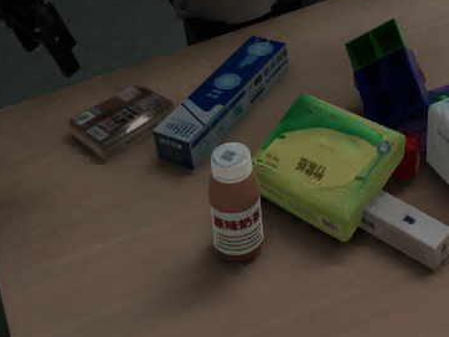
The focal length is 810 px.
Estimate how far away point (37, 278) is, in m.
0.87
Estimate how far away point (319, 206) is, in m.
0.82
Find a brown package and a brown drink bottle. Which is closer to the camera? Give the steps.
Brown package: pixel (129, 105), depth ≈ 104.6 cm
Brown drink bottle: pixel (227, 210), depth ≈ 79.0 cm
Compare the depths: 79.0 < 104.6
Closer: brown drink bottle
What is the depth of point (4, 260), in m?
0.90
